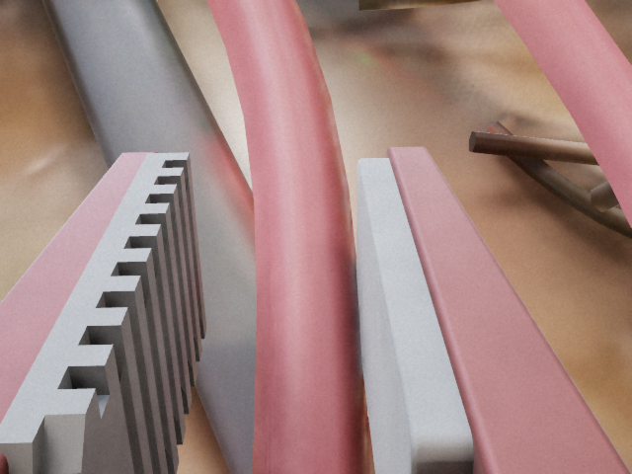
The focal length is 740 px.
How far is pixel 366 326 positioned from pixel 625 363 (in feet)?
0.431

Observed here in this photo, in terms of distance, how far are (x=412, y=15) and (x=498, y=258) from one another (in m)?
0.087

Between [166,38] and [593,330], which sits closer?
[593,330]

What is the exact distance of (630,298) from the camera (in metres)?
0.182

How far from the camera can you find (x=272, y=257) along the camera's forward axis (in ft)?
0.245

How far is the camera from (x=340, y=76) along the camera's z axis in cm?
21.8

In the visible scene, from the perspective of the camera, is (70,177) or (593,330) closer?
(593,330)

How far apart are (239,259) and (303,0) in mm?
101

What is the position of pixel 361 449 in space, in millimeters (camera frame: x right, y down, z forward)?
(4, 19, 67)

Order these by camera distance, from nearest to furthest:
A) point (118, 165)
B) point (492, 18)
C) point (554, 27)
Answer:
point (118, 165) < point (554, 27) < point (492, 18)

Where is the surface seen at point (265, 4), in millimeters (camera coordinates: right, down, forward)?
(-6, -28, 90)

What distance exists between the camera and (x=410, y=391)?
39 millimetres

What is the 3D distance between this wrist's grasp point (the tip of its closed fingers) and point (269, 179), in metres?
0.007

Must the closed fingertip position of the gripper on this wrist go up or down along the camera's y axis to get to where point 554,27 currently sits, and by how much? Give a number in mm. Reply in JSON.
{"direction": "up", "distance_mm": 26}

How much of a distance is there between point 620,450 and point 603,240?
0.054 meters

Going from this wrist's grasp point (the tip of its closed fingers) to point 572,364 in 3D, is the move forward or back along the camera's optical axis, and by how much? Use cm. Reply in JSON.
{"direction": "forward", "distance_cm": 9.8}

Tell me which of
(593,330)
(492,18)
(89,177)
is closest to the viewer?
(593,330)

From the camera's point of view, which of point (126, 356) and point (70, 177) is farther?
point (70, 177)

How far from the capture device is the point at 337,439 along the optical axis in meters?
0.064

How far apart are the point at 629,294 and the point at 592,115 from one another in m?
0.109

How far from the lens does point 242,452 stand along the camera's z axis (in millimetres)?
151

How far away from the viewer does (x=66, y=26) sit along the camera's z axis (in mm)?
211

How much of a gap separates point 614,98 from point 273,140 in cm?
4.0

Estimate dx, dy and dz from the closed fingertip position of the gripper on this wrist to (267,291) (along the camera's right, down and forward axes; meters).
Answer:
(-0.001, 0.005, -0.002)

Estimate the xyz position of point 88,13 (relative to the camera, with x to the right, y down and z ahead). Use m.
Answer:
(-0.065, -0.064, 0.213)

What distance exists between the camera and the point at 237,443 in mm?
152

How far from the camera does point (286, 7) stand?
9.1 cm
